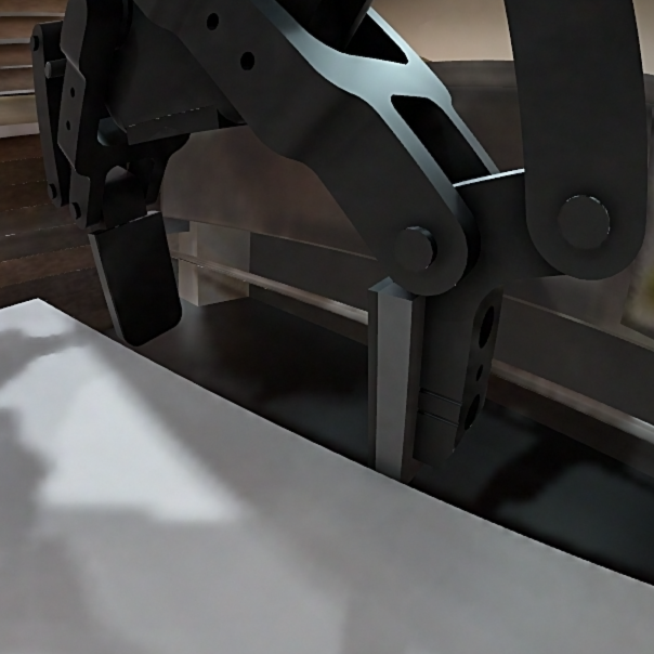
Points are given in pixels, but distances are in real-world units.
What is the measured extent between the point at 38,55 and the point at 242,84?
0.096 m

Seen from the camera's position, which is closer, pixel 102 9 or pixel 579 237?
pixel 579 237

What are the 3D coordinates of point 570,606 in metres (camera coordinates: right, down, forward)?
(0.033, 0.036, 0.042)

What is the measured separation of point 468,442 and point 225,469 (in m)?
0.105

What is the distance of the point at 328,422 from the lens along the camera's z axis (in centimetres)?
15.2

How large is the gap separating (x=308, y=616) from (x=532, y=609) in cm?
2.9

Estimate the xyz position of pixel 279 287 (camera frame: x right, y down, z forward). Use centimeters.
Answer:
(-1.7, -1.4, 15.3)

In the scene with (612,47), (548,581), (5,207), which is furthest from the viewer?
(5,207)

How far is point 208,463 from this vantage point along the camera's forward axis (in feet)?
0.221

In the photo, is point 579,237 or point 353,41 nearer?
point 579,237

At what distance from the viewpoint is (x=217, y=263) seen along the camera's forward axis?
0.185 meters

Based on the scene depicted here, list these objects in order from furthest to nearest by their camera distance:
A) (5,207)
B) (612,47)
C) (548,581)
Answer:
1. (5,207)
2. (548,581)
3. (612,47)

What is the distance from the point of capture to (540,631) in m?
0.039

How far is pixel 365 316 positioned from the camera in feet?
0.414

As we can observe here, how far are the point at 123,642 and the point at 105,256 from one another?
99 mm

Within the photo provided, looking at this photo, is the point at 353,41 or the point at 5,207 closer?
the point at 353,41

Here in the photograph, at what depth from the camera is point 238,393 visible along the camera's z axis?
0.167 m

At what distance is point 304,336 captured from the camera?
23.1cm

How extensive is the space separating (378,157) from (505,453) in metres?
0.126

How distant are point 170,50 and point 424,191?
0.051 metres

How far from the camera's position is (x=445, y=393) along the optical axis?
6.0 centimetres

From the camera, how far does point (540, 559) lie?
0.050 meters

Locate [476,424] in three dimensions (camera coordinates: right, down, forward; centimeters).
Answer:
(5.8, 3.7, 15.6)
